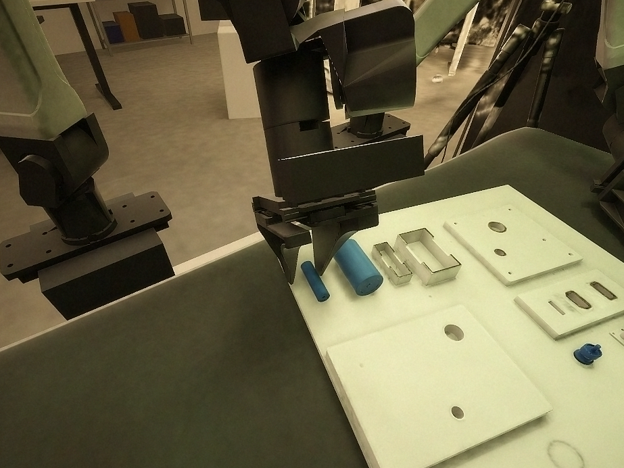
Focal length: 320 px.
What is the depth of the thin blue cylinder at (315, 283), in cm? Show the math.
Physical size ~ 5.0 cm
Endpoints: (304, 261), (325, 300)
Size in the image = sqrt((325 - 304)**2 + (300 - 261)**2) = 44 px
Distance from the camera = focal length * physical size / size in the image = 320 * 5.0 / 44 = 36.4 cm
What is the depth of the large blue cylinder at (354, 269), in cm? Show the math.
Physical size ~ 3.2 cm
Endpoints: (345, 277), (369, 259)
Size in the image = sqrt((369 - 345)**2 + (277 - 259)**2) = 30 px
Distance from the camera = focal length * physical size / size in the image = 320 * 3.2 / 30 = 34.1 cm
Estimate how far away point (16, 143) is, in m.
0.297
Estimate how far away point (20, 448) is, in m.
0.247
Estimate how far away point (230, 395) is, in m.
0.275
